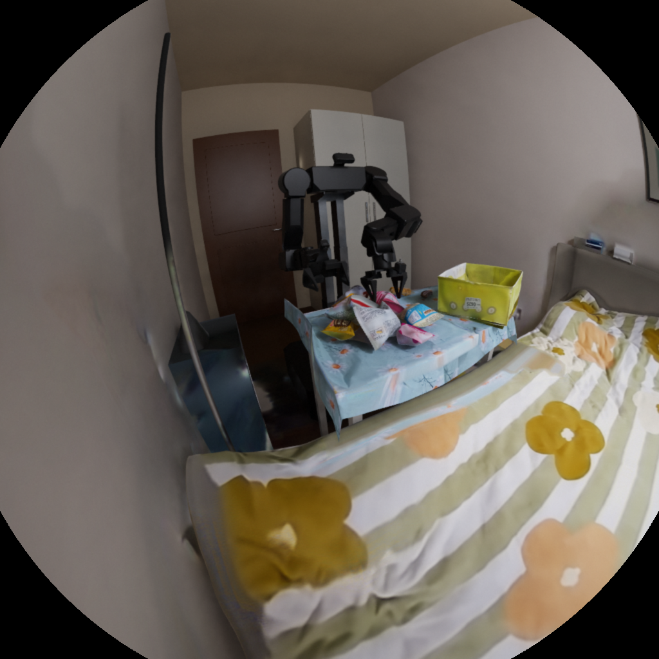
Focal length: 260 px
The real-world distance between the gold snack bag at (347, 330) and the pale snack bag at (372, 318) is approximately 0.069 meters.
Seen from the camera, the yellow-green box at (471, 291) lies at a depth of 0.703 meters.
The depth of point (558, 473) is 0.373 meters.
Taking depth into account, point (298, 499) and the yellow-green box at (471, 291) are 0.714 meters apart.
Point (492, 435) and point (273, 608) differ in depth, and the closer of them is point (273, 608).
